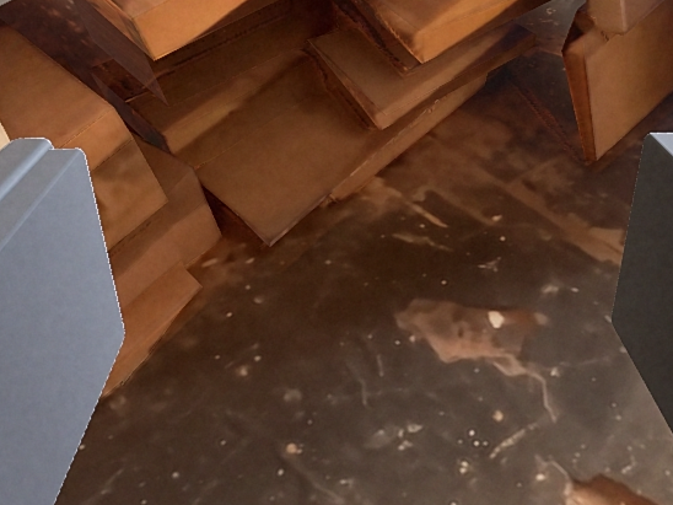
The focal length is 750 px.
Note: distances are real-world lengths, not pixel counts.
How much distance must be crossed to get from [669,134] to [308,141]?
0.881 metres

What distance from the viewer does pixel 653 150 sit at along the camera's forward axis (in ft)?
0.229

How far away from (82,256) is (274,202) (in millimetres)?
814

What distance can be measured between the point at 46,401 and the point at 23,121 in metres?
0.680

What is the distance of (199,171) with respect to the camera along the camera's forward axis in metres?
0.908

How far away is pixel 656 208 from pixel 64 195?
54mm

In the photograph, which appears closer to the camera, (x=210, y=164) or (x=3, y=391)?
(x=3, y=391)

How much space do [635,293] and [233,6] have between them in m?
0.660

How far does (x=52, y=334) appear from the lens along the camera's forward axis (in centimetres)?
6.4

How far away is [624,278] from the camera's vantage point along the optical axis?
7.8cm

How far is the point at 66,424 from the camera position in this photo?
0.066 m

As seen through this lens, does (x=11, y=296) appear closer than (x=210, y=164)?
Yes

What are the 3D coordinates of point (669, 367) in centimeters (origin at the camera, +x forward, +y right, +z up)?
(6.7, 3.1, -1.1)

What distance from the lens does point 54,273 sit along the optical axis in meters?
0.065

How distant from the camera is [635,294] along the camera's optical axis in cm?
7.5

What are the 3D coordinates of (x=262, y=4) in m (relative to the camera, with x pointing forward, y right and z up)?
(0.699, -0.068, 0.227)

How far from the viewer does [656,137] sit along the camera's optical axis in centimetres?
7.0

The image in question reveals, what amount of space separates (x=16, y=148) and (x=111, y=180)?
0.661 meters

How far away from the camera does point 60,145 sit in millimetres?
652

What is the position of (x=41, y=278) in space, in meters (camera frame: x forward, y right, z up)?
(0.062, -0.024, -0.002)
